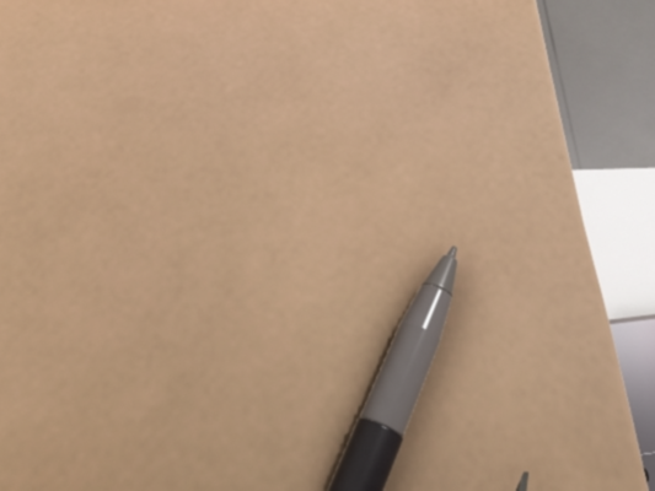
Which is closest to the camera between the spot at pixel column 616, row 150 and the black pen seen at column 414, row 343?
The black pen seen at column 414, row 343 is in front.
Now determine: the spot at pixel column 90, row 25 or the spot at pixel column 155, row 251, which is farther from the camera?
The spot at pixel column 90, row 25 is further away.
Distance from the black pen seen at column 414, row 343 to the spot at pixel column 643, row 124?
About 1202 millimetres apart.
Depth estimate for the spot at pixel column 643, row 124, please.
Somewhere near 1150 millimetres.
Depth of the spot at pixel column 123, row 419 from the viewer?
I'd say 128 millimetres.
